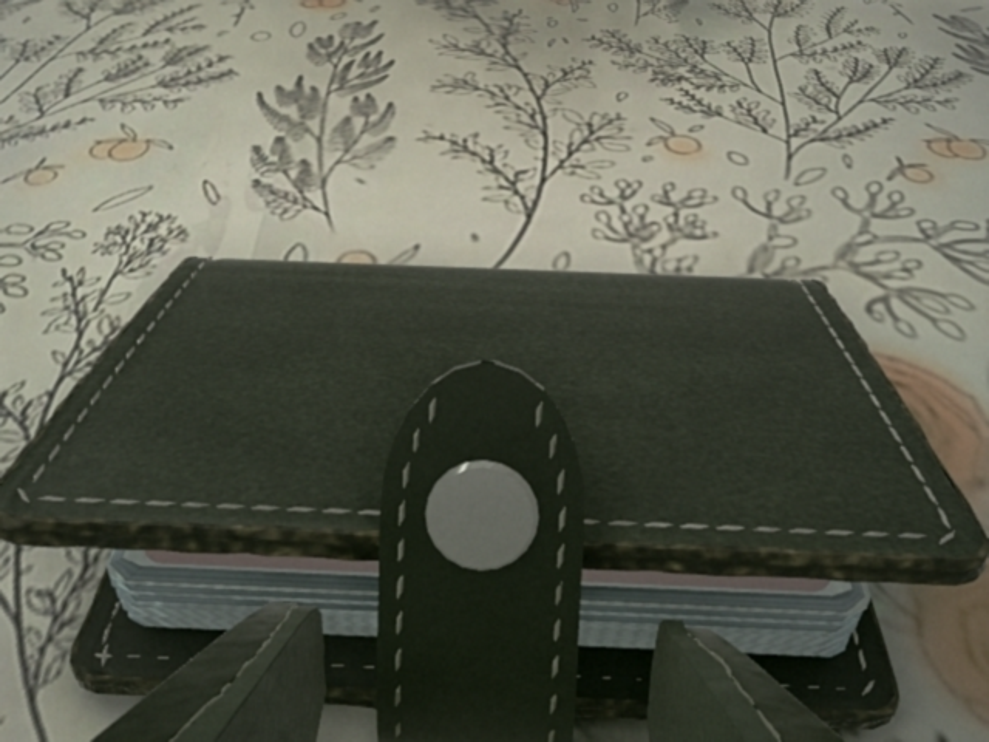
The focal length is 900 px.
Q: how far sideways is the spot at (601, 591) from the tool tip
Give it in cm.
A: Compared with the fingertips, the spot at (601, 591) sits off to the side by 1.4 cm right.
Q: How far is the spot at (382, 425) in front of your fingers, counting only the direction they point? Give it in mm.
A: The spot at (382, 425) lies ahead of the gripper tips, along the gripper axis, by 19 mm.
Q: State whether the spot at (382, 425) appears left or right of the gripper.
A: To grasp the spot at (382, 425), the jaws have to slide left.
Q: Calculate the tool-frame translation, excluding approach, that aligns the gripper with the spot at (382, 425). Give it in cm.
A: Aligning the claw with the spot at (382, 425) in the gripper's own frame takes 1.3 cm left and 1.7 cm up.
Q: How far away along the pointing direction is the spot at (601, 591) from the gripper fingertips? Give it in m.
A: The gripper's remaining advance to be level with the spot at (601, 591) is 0.011 m.
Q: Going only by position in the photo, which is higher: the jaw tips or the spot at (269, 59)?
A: In the photo, the spot at (269, 59) appears higher than the jaw tips.
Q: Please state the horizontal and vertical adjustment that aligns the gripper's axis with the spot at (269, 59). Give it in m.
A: To line the gripper up with the spot at (269, 59) in its own frame, it should move 0.064 m left and 0.038 m up.
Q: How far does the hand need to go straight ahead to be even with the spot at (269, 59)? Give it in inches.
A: The approach depth from the fingertips to the spot at (269, 59) is about 7.5 in.
